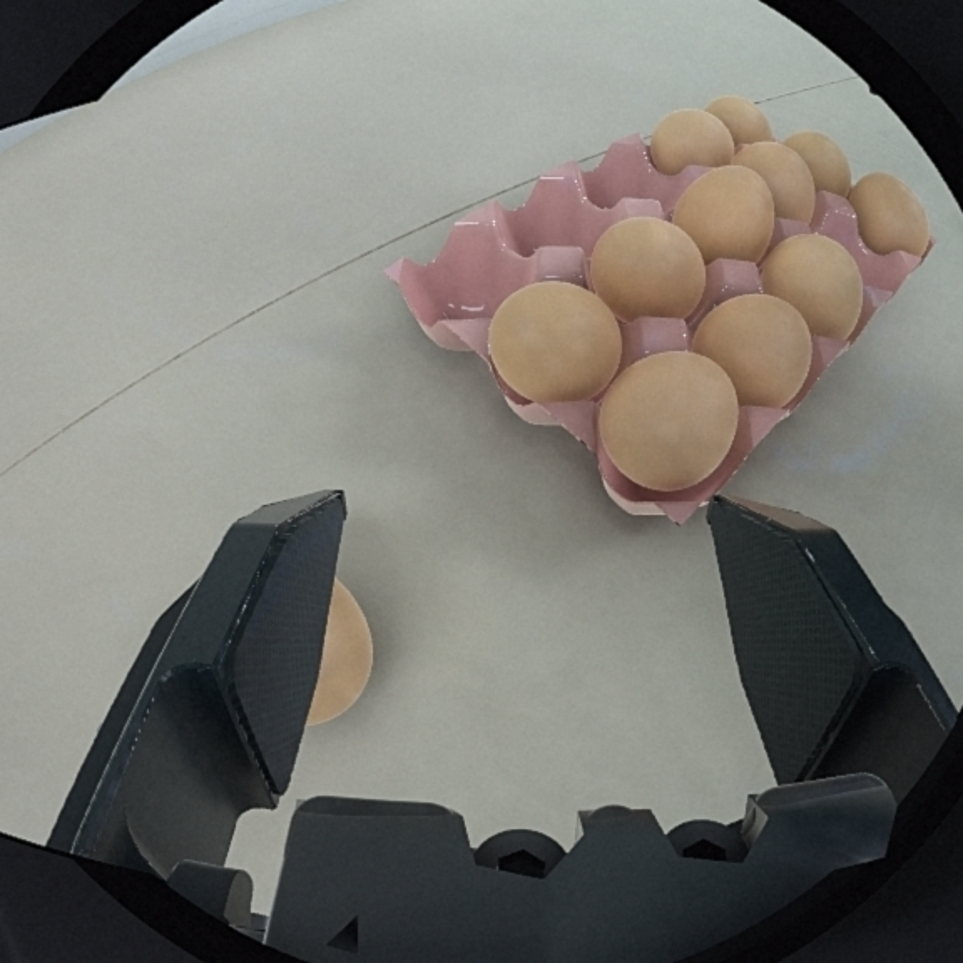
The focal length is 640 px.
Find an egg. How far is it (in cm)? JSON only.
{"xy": [681, 412], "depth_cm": 17.0}
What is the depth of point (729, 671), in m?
0.189
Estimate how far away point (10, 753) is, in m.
0.170
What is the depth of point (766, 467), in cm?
22.7
